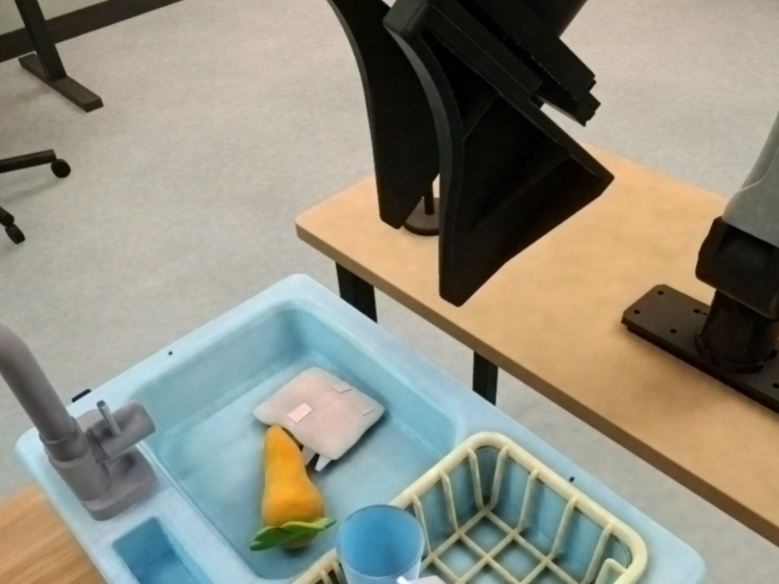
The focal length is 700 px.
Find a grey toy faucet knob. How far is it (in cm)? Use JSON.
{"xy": [115, 437], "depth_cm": 43.5}
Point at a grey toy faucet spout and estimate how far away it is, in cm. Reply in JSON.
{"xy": [50, 421], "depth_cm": 39.8}
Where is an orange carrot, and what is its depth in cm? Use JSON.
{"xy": [304, 509], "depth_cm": 46.5}
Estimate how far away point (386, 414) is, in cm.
56.8
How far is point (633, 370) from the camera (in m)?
0.659
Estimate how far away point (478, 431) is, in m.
0.480
